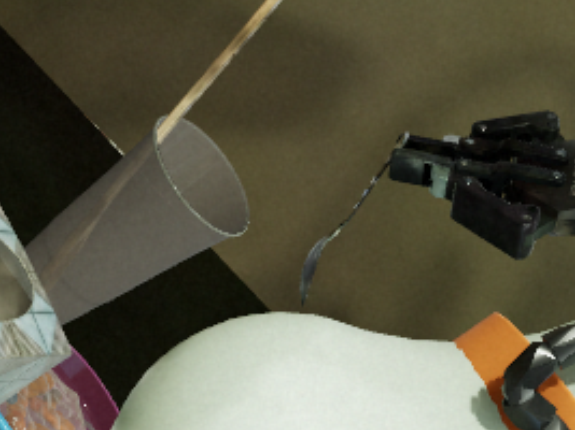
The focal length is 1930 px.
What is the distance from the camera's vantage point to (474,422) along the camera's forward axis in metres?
0.59

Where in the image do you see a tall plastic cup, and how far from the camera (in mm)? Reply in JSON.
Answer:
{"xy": [156, 188], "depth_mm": 1311}

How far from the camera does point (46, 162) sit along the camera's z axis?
1544 millimetres

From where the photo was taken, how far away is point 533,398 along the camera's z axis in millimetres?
577

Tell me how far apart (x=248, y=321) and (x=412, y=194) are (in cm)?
103.8

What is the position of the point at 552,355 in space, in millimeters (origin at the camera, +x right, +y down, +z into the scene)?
(77, 41, 572)

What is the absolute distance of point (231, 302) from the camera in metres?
1.67

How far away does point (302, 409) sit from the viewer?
0.58 metres

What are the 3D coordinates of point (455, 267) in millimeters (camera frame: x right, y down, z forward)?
(144, 46, 1678)

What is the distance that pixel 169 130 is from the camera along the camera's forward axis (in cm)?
133.5

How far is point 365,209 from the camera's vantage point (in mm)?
1660

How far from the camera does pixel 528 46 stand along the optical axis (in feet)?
5.14
